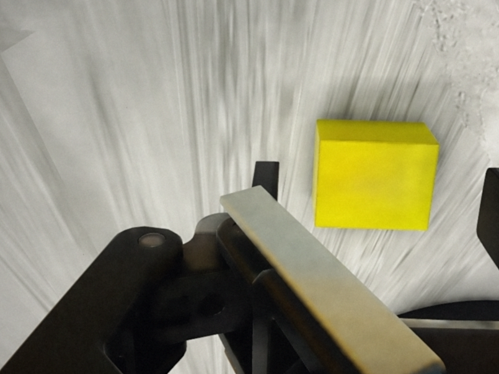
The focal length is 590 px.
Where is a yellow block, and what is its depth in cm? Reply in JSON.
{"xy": [370, 169], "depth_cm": 17.6}
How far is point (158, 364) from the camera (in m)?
0.115
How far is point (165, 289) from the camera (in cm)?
11.3
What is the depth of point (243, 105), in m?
0.191
